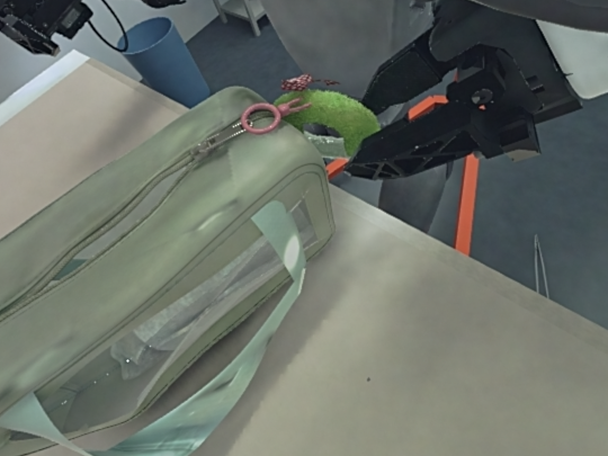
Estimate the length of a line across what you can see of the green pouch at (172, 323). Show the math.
True size ≈ 18.2 cm
Edges: (77, 184), (230, 408)
Size in the image = √((230 - 77)² + (408 - 184)²) = 271 px
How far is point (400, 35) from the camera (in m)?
0.280
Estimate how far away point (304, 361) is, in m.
0.235
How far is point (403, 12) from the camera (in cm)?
26.0
